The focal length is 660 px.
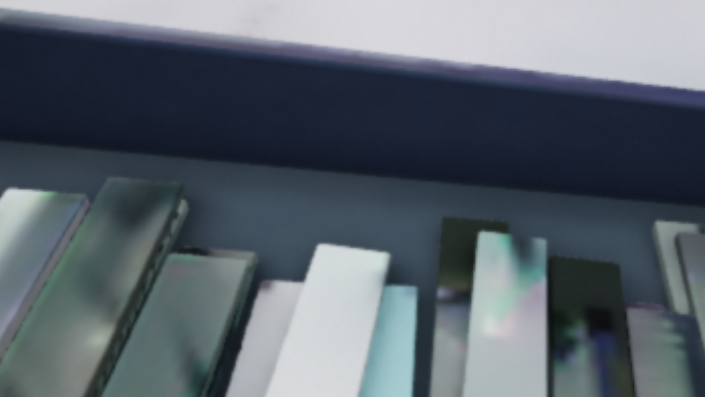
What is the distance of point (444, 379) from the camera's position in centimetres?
19.9

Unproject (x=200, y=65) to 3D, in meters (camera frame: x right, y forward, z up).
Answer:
(-0.048, 0.238, 0.045)

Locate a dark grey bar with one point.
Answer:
(661, 387)

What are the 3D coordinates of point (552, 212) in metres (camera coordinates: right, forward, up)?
(0.078, 0.248, -0.006)

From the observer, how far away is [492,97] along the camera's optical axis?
0.746 feet

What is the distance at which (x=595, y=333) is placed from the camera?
0.20 m

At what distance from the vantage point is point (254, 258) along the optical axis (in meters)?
0.23

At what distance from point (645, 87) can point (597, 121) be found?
0.070ft

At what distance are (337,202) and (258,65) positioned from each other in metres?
0.06

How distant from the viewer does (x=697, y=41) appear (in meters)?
0.33

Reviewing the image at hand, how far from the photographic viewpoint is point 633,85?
0.722 feet

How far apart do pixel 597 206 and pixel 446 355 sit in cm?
9.2

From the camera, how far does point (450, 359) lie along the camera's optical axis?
0.667 feet

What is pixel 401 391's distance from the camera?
19.8 centimetres

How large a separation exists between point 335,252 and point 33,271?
3.37 inches

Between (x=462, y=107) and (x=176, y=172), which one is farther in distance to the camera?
(x=176, y=172)
